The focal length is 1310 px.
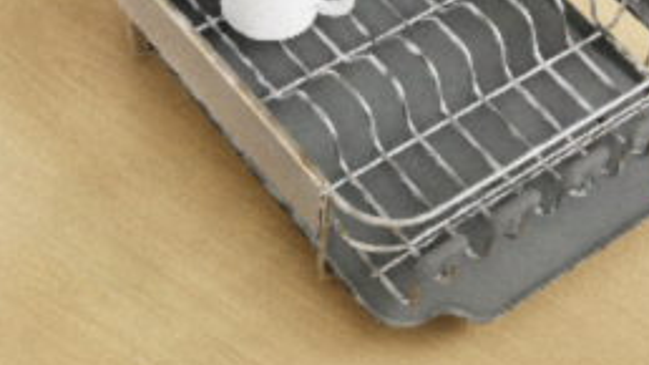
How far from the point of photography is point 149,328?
89.2cm

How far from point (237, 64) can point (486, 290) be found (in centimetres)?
25.5

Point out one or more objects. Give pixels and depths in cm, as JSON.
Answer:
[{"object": "dish rack", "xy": [403, 122], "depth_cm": 96.4}]

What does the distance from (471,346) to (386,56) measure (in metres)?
0.237

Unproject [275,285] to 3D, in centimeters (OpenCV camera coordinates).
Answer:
(-3.4, 7.2, 91.6)

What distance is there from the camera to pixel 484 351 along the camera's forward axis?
89.5cm

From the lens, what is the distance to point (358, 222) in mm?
914

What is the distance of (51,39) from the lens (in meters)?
1.033

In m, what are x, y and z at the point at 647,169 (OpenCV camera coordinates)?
(0.237, -0.009, 0.957)

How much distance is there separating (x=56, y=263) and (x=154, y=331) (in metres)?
0.088

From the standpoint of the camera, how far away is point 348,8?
971 millimetres

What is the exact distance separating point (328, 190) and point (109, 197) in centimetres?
20.7

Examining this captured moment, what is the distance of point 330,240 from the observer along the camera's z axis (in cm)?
90.5

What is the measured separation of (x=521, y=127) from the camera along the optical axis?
3.181 feet

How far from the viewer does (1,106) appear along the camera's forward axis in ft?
3.257
